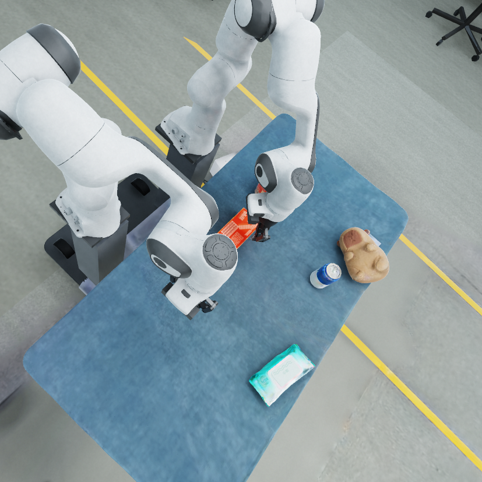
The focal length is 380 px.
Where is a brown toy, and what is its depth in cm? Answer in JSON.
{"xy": [369, 259], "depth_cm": 130.9}
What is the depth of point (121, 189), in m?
2.12
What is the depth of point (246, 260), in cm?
133.2
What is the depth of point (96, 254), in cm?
131.7
